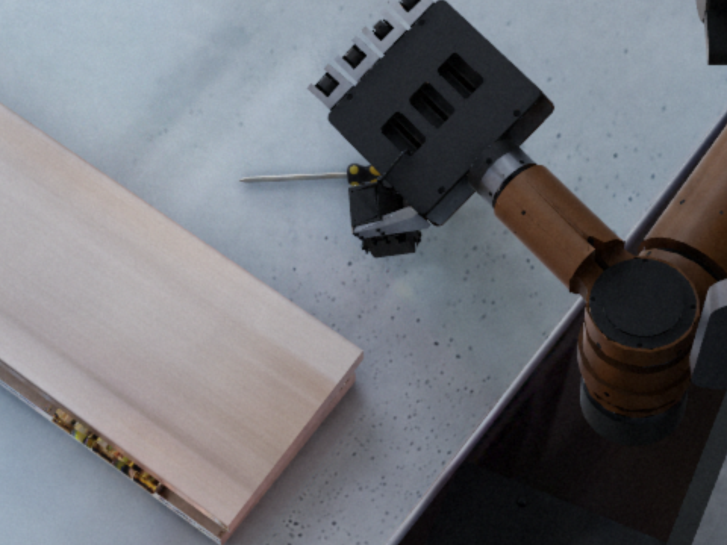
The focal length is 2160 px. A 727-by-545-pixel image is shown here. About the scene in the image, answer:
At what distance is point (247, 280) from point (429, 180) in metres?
0.179

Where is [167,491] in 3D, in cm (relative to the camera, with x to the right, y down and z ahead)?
(-14.8, 16.5, 162.9)

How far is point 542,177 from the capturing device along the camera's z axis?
1.531m

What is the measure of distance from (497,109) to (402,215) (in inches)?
4.07

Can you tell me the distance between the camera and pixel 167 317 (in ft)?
5.404

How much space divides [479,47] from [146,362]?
346 millimetres

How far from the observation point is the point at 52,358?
1.639 metres

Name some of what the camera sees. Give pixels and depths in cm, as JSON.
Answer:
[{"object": "light wooden board", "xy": [249, 359], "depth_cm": 163.1}]

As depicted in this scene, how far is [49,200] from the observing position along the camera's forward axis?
5.538 feet

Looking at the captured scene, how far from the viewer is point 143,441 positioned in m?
1.611

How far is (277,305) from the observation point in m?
1.647

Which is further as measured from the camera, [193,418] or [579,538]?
[579,538]

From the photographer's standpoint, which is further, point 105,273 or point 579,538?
point 579,538

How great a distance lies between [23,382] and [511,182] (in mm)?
411

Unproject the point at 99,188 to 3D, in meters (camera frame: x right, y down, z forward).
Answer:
(-0.207, -0.066, 1.690)

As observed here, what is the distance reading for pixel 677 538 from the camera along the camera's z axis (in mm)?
1109

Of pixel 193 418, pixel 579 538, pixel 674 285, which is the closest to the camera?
pixel 674 285

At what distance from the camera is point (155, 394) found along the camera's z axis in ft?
5.329
